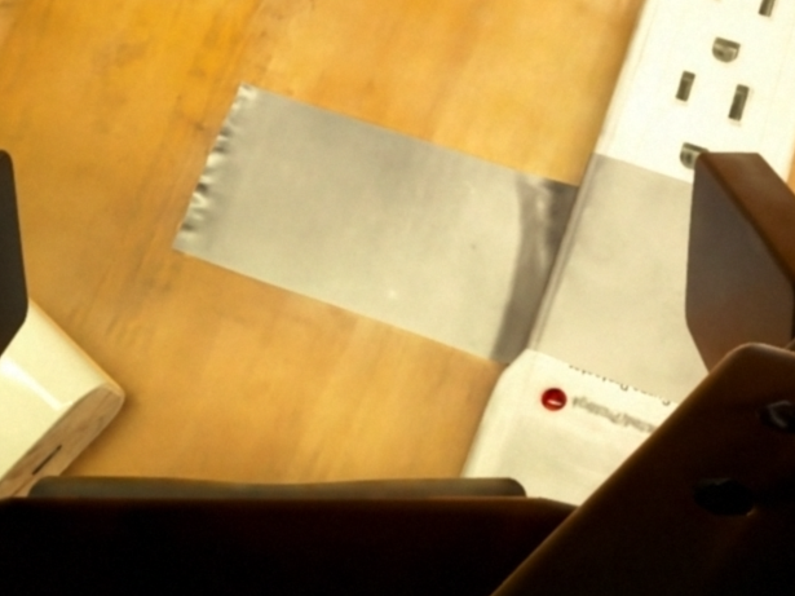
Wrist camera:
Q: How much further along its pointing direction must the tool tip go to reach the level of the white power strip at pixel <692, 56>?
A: 13.0 centimetres
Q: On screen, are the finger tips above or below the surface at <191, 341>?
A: Above
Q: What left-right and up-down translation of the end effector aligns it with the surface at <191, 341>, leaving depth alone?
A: Left by 4.8 centimetres / down by 8.0 centimetres
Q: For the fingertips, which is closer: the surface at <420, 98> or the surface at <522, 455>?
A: The surface at <522, 455>
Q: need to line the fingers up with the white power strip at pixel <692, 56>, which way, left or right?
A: Right
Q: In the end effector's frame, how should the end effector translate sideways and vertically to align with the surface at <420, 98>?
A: Right by 0.6 centimetres / down by 3.2 centimetres
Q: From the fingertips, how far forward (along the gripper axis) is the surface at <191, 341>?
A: 11.4 centimetres
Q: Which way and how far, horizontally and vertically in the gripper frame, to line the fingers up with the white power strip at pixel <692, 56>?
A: Right by 7.0 centimetres / down by 1.4 centimetres
